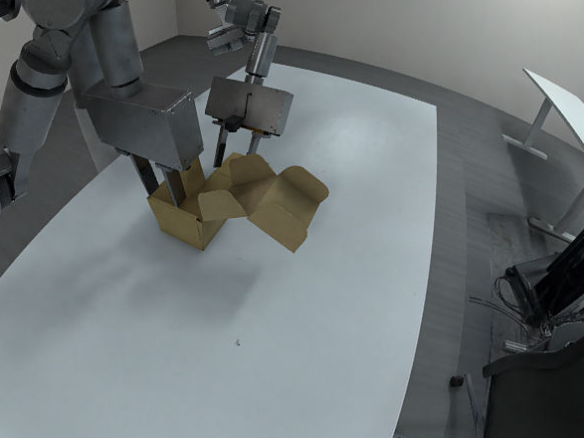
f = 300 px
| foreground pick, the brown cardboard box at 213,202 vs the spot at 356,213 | the brown cardboard box at 213,202 |
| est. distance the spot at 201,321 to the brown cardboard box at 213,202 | 18 cm |
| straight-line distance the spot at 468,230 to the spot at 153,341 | 178 cm |
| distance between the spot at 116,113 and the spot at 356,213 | 46 cm |
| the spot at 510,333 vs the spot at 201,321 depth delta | 75 cm |
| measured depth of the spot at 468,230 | 162 cm |
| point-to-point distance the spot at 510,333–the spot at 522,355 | 87 cm |
